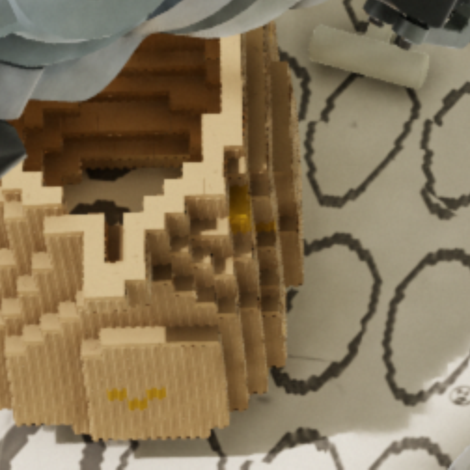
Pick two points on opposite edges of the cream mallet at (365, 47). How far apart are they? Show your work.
Physical size ≈ 4.3 cm
Opposite edges: (313, 33), (428, 64)
Size in pixels = √((428 - 313)² + (64 - 33)²) = 119 px
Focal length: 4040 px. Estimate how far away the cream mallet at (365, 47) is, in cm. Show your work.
Depth = focal length × physical size / size in pixels = 4040 × 4.3 / 119 = 146.0 cm
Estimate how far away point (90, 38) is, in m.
0.99
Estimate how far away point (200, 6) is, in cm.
106.2
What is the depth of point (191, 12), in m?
1.06
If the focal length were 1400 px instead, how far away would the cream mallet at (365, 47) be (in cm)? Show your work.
Depth = focal length × physical size / size in pixels = 1400 × 4.3 / 119 = 50.6 cm
